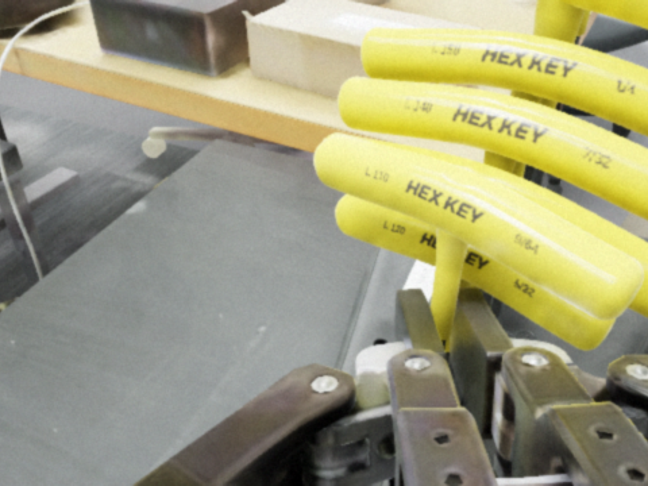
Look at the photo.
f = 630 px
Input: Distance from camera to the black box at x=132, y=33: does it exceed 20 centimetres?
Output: yes
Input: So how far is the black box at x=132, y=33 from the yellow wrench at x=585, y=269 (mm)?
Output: 479 millimetres
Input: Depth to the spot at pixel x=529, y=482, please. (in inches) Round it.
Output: 4 inches
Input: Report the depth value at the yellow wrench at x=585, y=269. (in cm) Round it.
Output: 11 centimetres
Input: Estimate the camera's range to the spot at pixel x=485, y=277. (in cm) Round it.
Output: 15 centimetres
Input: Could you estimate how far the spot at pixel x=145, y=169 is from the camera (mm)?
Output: 1885 millimetres
